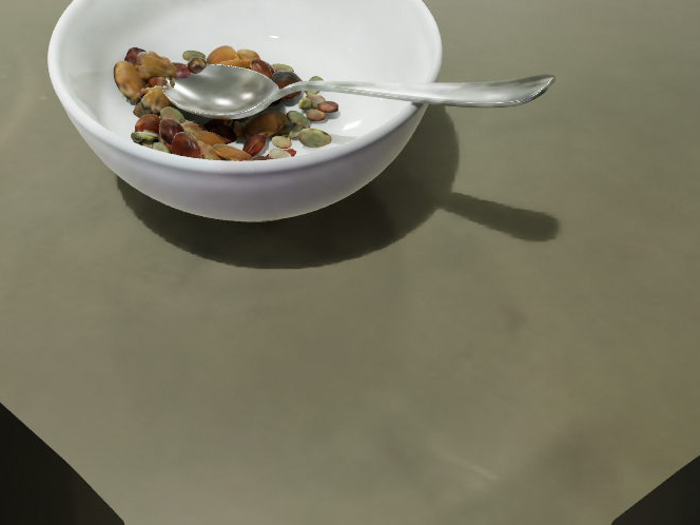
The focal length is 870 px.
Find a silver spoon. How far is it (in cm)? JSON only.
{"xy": [214, 84], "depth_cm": 40.8}
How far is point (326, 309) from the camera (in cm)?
36.0
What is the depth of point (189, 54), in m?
0.42
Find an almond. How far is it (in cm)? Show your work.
Location: (274, 122)
Edges: (244, 128), (309, 123)
Span in the image = sqrt((309 - 244)^2 + (128 - 123)^2) = 65 px
True span ≈ 3.1 cm
Depth = focal length * true span / span in the image = 870 * 3.1 / 65 = 41.5 cm
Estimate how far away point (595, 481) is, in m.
0.31
